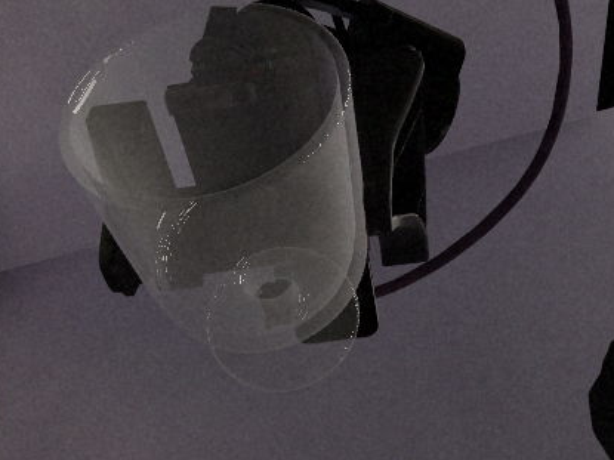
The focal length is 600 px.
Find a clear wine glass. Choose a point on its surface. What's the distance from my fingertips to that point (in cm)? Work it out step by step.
Where the fingertips would meet: pixel (297, 339), depth ≈ 8.1 cm
Clear wine glass: pixel (227, 130), depth ≈ 19.1 cm
Forward = object depth − fingertip depth = 19.1 − 8.1 = 11.0 cm
Right of the fingertips ≈ -1.8 cm
Down from the fingertips ≈ -3.5 cm
Total distance = √(forward² + right² + down²) = √(11.0² + (-1.8)² + (-3.5)²) = 11.7 cm
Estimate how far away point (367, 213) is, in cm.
15.5
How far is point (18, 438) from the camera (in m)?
0.58
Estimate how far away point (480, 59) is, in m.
0.82
